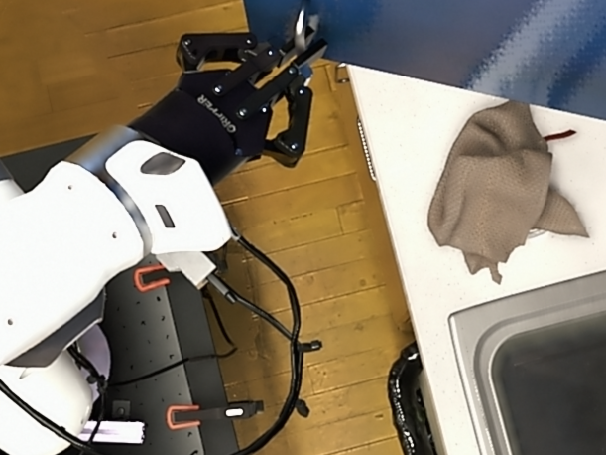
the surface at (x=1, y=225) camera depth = 0.83 metres
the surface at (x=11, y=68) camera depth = 2.57 metres
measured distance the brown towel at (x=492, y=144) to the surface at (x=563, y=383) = 0.36 metres
